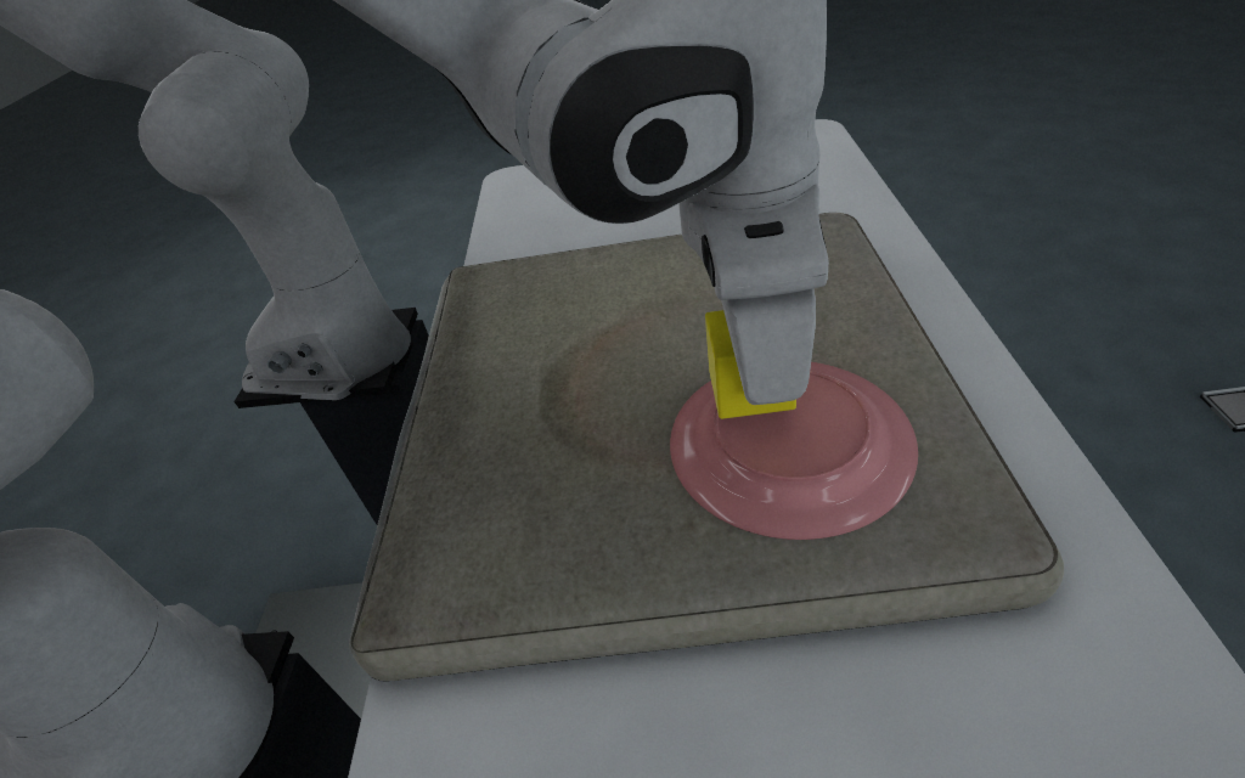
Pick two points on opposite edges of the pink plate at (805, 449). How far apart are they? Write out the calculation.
Actual size ~ 19.4 cm
Edge pixels: (677, 475), (914, 432)
Size in the image = sqrt((914 - 677)**2 + (475 - 432)**2) = 241 px
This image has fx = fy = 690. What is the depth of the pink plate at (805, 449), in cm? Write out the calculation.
Depth = focal length * actual size / size in the image = 690 * 19.4 / 241 = 55.5 cm
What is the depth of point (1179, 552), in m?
1.268
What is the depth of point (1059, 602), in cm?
49.7
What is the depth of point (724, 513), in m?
0.529
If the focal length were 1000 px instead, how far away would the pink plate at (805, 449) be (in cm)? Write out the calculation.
Depth = focal length * actual size / size in the image = 1000 * 19.4 / 241 = 80.5 cm
